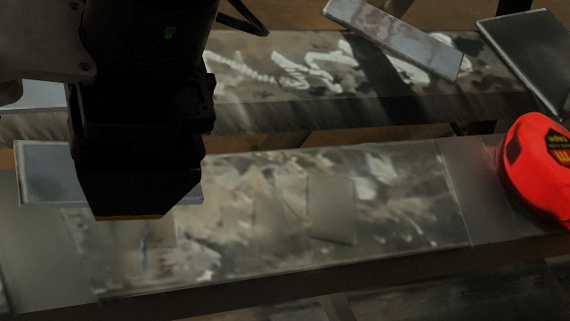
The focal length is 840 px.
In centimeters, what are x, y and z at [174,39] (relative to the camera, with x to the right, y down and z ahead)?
(-4.8, -5.2, 36.3)

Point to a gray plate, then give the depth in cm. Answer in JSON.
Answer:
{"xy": [372, 30], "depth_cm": 69.3}

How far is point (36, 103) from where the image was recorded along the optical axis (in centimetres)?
52.3

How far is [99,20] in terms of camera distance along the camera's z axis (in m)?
0.364

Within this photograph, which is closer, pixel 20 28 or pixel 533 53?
pixel 20 28

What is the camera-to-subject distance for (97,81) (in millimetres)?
374

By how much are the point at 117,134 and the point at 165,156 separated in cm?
3.6

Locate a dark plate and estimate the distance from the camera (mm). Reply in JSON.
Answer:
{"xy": [538, 50], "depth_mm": 758}

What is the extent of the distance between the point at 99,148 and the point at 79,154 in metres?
0.014

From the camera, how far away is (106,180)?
1.283 ft

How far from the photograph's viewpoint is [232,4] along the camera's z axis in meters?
0.331

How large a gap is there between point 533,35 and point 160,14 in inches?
20.03

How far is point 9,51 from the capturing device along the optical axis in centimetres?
36.7

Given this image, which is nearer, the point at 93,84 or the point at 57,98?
the point at 93,84

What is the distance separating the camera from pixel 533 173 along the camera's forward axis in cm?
60.7

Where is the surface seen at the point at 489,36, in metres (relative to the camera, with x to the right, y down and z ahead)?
(0.182, -0.110, 0.748)

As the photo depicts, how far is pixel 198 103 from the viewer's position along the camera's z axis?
39.1 centimetres

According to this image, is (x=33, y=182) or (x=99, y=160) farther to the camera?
(x=33, y=182)

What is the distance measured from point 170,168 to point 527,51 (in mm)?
453
